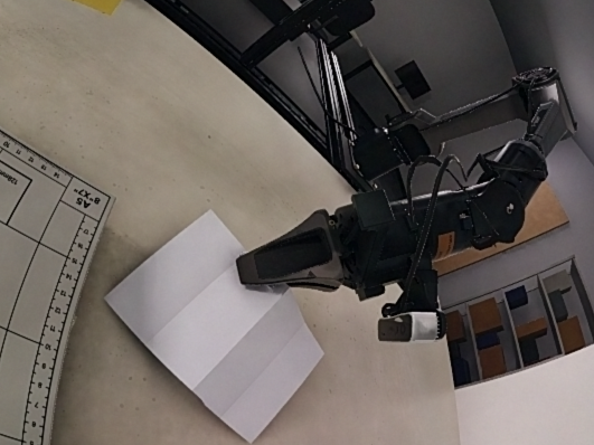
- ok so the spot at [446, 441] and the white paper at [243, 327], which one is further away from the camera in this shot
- the spot at [446, 441]
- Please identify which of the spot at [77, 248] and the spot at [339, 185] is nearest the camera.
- the spot at [77, 248]
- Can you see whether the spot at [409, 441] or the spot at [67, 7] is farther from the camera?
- the spot at [409, 441]
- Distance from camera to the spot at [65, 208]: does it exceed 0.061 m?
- yes
